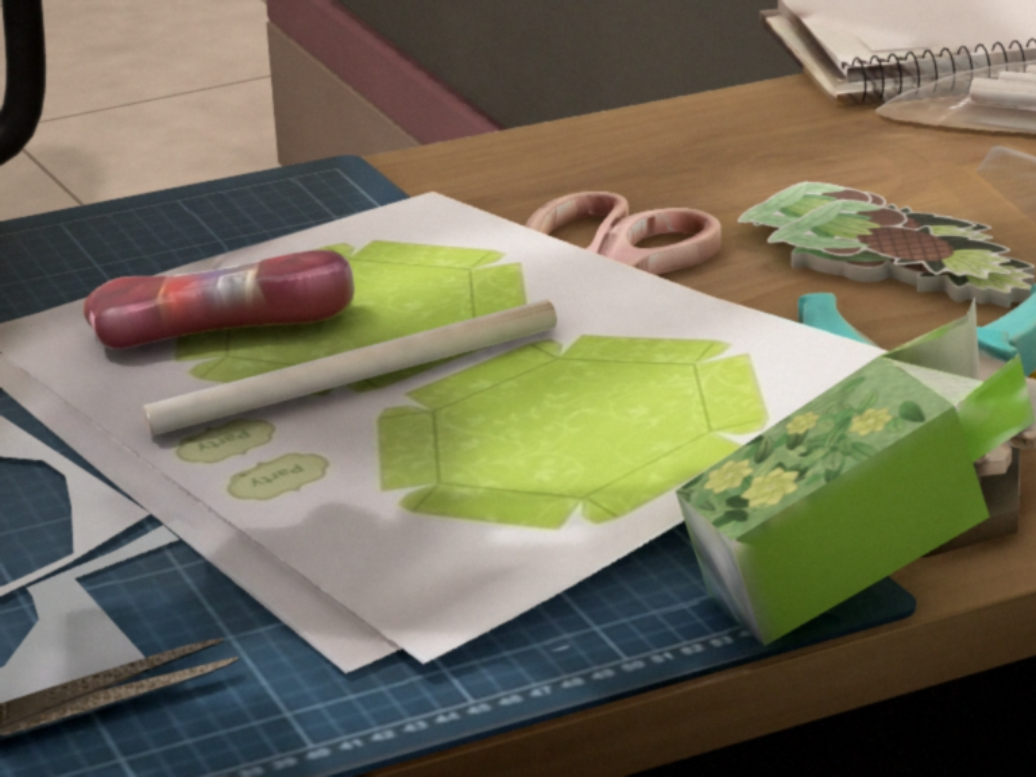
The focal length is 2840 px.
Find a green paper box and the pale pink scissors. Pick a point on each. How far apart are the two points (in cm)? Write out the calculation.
Green paper box: at (789, 565), depth ≈ 84.1 cm
Pale pink scissors: at (560, 212), depth ≈ 116.5 cm
Gap across the image ≈ 15.0 cm
Depth gap = 116.5 - 84.1 = 32.4 cm
Distance = sqrt(gap across the image^2 + depth gap^2) = sqrt(15.0^2 + 32.4^2) = 35.7 cm
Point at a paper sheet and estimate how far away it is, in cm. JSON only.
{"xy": [298, 607], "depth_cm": 88.3}
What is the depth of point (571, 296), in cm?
106.1
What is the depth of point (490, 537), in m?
0.905
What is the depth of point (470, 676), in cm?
84.9
